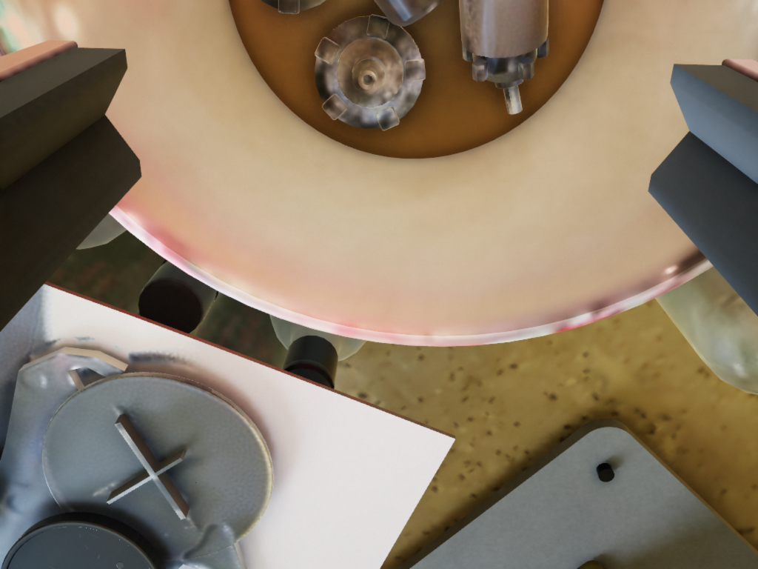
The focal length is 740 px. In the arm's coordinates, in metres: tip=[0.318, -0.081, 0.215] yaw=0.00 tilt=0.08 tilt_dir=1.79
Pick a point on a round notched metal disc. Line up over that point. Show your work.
Round notched metal disc: pixel (364, 83)
Going straight down, the gripper lands at: (400, 35)
Offset right in the image: about -0.011 m
Offset up in the image: about -0.013 m
Image right, in the arm's axes = (cos(yaw), sin(yaw)) = (cos(0.00), sin(0.00)) = (1.000, 0.000)
Image up, in the arm's axes = (-sin(yaw), cos(yaw)) = (0.000, 1.000)
Move = offset right * image right + offset up * image up = -0.011 * (1.000, 0.000) + (-0.013) * (0.000, 1.000) = (-0.011, -0.013) m
New position = tip + move = (0.318, -0.081) + (-0.011, -0.013) = (0.307, -0.094) m
Length of the move = sqrt((-0.011)^2 + (-0.013)^2) = 0.017 m
Lined up before moving (within 0.02 m)? 0.017 < 0.02, so yes
